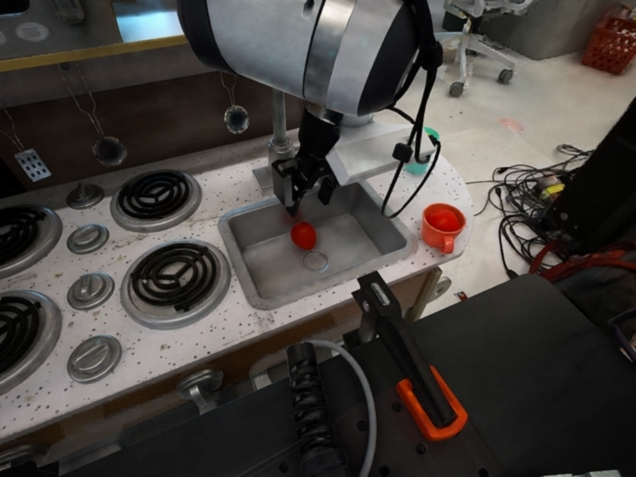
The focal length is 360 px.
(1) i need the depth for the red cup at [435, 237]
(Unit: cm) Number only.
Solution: 48.5
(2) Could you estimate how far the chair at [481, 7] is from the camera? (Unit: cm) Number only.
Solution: 169.5
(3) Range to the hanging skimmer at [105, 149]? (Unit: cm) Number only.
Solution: 51.3
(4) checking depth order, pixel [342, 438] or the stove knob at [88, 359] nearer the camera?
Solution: pixel [342, 438]
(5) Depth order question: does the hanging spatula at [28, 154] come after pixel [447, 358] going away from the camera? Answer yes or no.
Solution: yes
